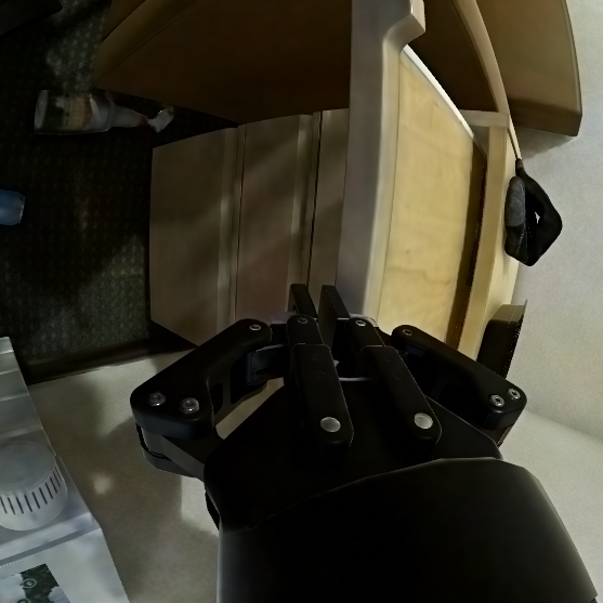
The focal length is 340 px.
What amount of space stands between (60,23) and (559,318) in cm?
130.3

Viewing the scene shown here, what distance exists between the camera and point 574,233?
635 mm

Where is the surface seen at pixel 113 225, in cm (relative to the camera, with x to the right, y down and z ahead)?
(-42.1, -18.1, 68.8)

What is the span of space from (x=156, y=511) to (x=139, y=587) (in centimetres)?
10.9

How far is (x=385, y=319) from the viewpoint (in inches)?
8.02

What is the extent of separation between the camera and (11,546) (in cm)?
11.5

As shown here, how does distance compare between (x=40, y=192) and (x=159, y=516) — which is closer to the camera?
(x=159, y=516)

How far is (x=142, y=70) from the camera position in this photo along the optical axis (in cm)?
44.1

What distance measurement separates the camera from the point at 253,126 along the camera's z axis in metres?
0.45

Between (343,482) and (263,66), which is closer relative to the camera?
(343,482)

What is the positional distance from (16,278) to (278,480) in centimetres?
74.3

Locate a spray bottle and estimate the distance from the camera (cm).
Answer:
(66, 112), 49.0 cm

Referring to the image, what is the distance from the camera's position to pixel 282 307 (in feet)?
1.54

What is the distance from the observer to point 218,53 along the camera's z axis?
0.40m

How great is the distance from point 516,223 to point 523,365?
0.59 m

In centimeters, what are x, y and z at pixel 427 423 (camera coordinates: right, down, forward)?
(3.2, 3.0, 7.9)

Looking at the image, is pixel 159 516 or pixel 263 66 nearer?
pixel 159 516

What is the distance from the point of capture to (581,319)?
2.090ft
